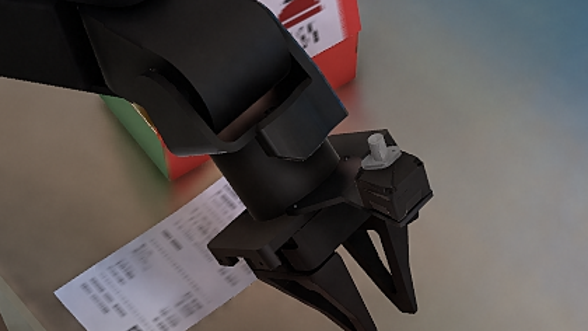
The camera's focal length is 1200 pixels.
camera range gap the spot at 514,107 over the spot at 163,27 = 268mm
sensor-to-spot at 443,190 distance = 834mm
the spot at 91,302 depth value = 786mm
measured distance the spot at 443,190 to the spot at 111,324 = 243mm
spatial distance the spot at 182,174 to the spot at 91,302 = 116mm
distance camera to the spot at 182,174 = 848mm
distance from camera to the spot at 367,284 = 790mm
